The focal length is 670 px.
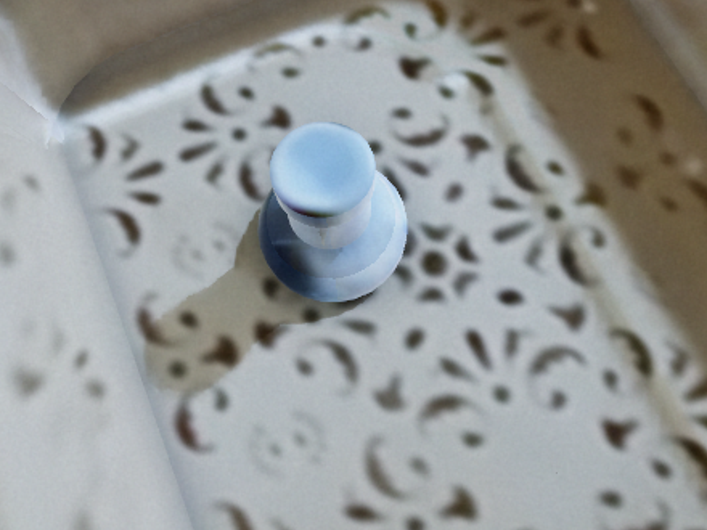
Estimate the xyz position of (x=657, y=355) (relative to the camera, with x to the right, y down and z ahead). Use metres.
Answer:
(0.065, 0.019, 0.143)

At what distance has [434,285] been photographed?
0.490 ft

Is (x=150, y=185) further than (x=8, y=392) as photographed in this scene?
Yes

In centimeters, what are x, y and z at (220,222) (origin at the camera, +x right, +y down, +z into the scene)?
(-3.1, -1.0, 15.5)

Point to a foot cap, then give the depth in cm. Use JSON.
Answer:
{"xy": [339, 201], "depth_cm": 11.9}

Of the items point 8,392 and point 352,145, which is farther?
point 352,145

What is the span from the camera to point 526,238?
15.2 cm

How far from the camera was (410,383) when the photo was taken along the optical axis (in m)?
0.143

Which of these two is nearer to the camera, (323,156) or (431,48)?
(323,156)

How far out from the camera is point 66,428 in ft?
0.366

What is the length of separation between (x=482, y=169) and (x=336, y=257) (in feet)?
0.144

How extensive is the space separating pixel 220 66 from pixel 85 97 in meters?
0.035

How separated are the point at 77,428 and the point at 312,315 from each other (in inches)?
2.12

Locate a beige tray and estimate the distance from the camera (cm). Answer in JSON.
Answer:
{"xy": [116, 4], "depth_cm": 15.4}

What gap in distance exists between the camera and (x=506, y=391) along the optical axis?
0.142 m

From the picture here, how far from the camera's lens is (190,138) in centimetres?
16.2

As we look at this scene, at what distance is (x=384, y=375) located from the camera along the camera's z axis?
5.65 inches

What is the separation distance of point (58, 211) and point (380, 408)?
0.275 ft

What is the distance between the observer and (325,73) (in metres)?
0.167
